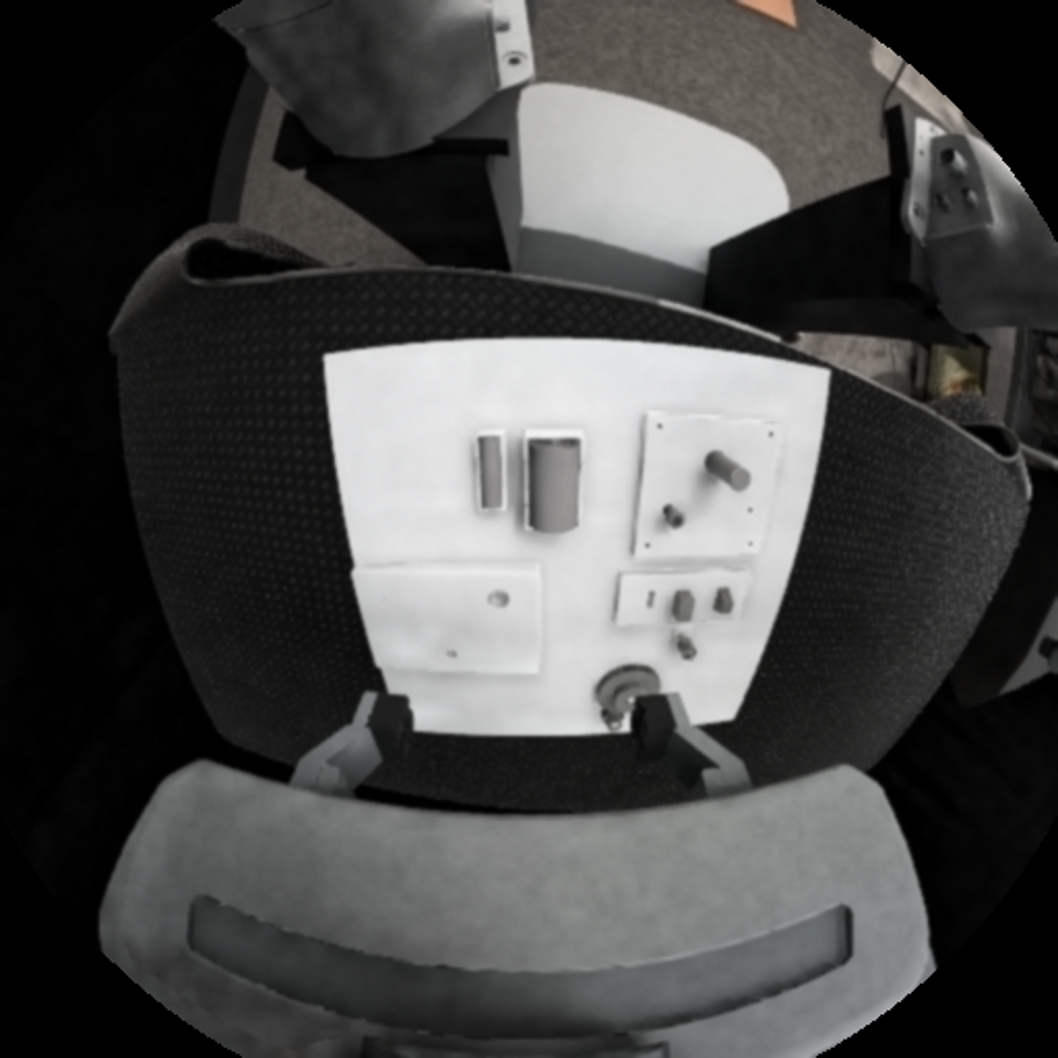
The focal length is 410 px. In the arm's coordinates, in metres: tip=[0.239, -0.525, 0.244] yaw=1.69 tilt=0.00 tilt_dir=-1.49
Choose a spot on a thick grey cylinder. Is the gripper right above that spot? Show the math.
Thick grey cylinder: pixel (556, 515)
Spot straight below the gripper: (526, 516)
Error right in the image: about 0.020 m
Error up in the image: about 0.006 m
Image right, in the arm's axes = (cos(yaw), sin(yaw)) = (cos(1.69), sin(1.69)) = (-0.119, 0.993)
Image up, in the arm's axes = (-sin(yaw), cos(yaw)) = (-0.993, -0.119)
Move = error right * image right + error up * image up = 0.020 * (-0.119, 0.993) + 0.006 * (-0.993, -0.119) = (-0.008, 0.019) m
New position = tip + move = (0.239, -0.525) + (-0.008, 0.019) = (0.231, -0.506) m
Distance to move = sqrt((-0.008)^2 + 0.019^2) = 0.021 m
Lined up (within 0.02 m)? 0.021 >= 0.02, so no
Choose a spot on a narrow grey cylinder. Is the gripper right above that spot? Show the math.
Narrow grey cylinder: pixel (492, 461)
Spot straight below the gripper: (526, 516)
Error right in the image: about -0.023 m
Error up in the image: about 0.037 m
Image right, in the arm's axes = (cos(yaw), sin(yaw)) = (cos(1.69), sin(1.69)) = (-0.119, 0.993)
Image up, in the arm's axes = (-sin(yaw), cos(yaw)) = (-0.993, -0.119)
Move = error right * image right + error up * image up = -0.023 * (-0.119, 0.993) + 0.037 * (-0.993, -0.119) = (-0.034, -0.027) m
New position = tip + move = (0.239, -0.525) + (-0.034, -0.027) = (0.205, -0.552) m
Distance to move = sqrt((-0.034)^2 + (-0.027)^2) = 0.043 m
Lined up (within 0.02 m)? 0.043 >= 0.02, so no
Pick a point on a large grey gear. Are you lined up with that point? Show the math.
Large grey gear: pixel (625, 682)
Spot straight below the gripper: (526, 516)
Error right in the image: about 0.092 m
Error up in the image: about -0.173 m
Image right, in the arm's axes = (cos(yaw), sin(yaw)) = (cos(1.69), sin(1.69)) = (-0.119, 0.993)
Image up, in the arm's axes = (-sin(yaw), cos(yaw)) = (-0.993, -0.119)
Move = error right * image right + error up * image up = 0.092 * (-0.119, 0.993) + (-0.173) * (-0.993, -0.119) = (0.161, 0.112) m
New position = tip + move = (0.239, -0.525) + (0.161, 0.112) = (0.400, -0.413) m
Distance to move = sqrt(0.161^2 + 0.112^2) = 0.196 m
Lined up (within 0.02 m)? 0.196 >= 0.02, so no
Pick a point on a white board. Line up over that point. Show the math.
White board: pixel (416, 416)
Spot straight below the gripper: (526, 516)
Error right in the image: about -0.077 m
Error up in the image: about 0.067 m
Image right, in the arm's axes = (cos(yaw), sin(yaw)) = (cos(1.69), sin(1.69)) = (-0.119, 0.993)
Image up, in the arm's axes = (-sin(yaw), cos(yaw)) = (-0.993, -0.119)
Move = error right * image right + error up * image up = -0.077 * (-0.119, 0.993) + 0.067 * (-0.993, -0.119) = (-0.057, -0.084) m
New position = tip + move = (0.239, -0.525) + (-0.057, -0.084) = (0.182, -0.609) m
Distance to move = sqrt((-0.057)^2 + (-0.084)^2) = 0.102 m
Already lined up (within 0.02 m)? 0.102 >= 0.02, so no
